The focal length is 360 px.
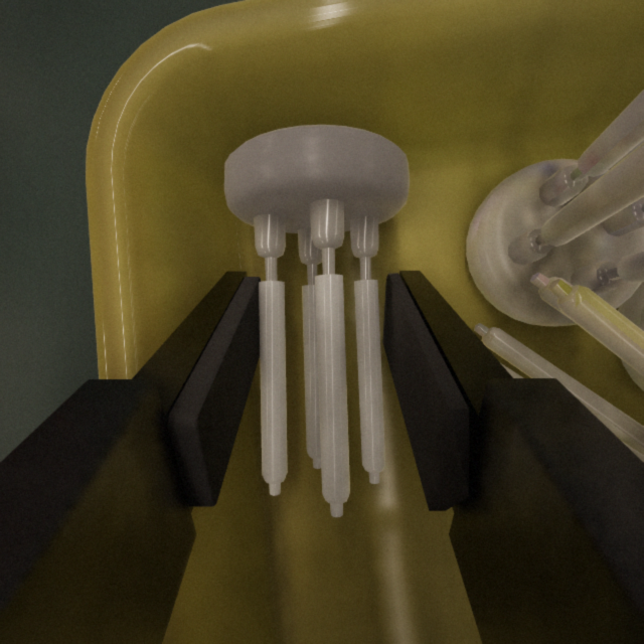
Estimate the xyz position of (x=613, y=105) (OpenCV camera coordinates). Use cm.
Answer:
(6.5, -4.8, 8.1)

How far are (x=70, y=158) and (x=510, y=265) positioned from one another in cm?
13.4

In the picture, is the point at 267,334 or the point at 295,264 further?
the point at 295,264

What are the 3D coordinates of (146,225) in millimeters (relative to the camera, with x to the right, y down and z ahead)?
(-33, -18, 68)

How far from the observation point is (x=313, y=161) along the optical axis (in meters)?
0.056

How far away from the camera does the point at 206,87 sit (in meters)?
0.071

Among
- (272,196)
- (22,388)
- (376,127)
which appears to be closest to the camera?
(272,196)

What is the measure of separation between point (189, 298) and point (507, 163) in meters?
0.081

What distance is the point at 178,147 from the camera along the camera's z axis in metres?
0.075

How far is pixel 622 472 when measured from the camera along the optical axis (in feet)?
0.081

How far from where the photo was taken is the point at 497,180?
8.8 centimetres

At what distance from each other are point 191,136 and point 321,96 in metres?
0.028

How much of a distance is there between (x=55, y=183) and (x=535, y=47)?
0.447 ft

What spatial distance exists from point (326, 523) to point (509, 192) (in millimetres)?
86

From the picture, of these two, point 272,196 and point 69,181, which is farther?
point 69,181

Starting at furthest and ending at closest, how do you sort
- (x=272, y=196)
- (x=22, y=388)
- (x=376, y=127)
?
(x=22, y=388)
(x=376, y=127)
(x=272, y=196)

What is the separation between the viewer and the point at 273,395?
0.232 feet

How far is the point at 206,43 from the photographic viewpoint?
0.213 feet

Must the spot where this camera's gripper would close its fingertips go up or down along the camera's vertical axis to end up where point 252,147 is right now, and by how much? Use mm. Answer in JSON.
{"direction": "up", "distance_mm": 25}

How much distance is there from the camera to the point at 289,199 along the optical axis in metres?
0.062

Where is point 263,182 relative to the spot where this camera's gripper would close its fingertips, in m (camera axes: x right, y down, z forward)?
(-0.010, -0.019, -0.019)

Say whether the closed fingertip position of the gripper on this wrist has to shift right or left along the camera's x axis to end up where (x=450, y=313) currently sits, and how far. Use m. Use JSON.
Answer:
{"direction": "right", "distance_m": 0.020}

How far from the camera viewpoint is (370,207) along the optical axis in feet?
0.221

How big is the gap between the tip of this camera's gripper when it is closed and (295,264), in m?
0.019

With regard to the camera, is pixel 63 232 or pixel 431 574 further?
pixel 63 232

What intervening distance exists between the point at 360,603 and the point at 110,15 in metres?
0.188

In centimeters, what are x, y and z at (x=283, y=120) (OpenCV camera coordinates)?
(-0.8, -4.4, 7.9)
